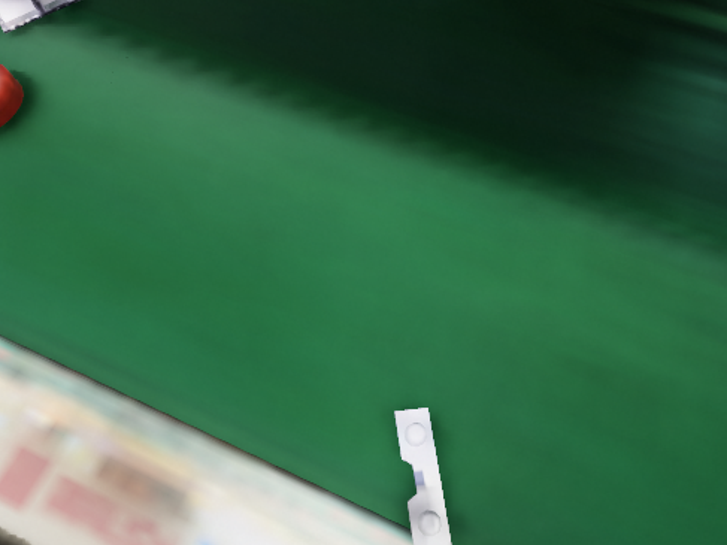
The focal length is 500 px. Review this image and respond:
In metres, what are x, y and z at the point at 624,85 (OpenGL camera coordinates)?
(0.112, 0.079, -0.208)

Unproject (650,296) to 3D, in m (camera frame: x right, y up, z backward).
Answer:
(0.101, -0.009, -0.169)

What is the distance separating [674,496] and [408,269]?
109mm

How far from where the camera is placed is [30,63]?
0.760ft

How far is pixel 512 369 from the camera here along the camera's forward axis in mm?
162

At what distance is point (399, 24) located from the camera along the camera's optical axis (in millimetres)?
229

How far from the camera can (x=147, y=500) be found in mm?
153

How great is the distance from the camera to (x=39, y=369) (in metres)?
0.172

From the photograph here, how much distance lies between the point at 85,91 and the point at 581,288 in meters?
0.220

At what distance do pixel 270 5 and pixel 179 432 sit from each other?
19.4 cm

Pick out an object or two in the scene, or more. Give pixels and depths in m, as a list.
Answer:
- small white notched bar (412, 441): 0.147 m

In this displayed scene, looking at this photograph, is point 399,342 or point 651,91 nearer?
point 399,342

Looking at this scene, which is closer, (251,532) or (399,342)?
(251,532)

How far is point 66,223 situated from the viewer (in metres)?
0.196

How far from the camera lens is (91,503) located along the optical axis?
0.154 metres

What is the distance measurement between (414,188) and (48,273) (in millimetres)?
139

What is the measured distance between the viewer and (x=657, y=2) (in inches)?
8.91

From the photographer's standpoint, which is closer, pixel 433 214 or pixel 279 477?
pixel 279 477
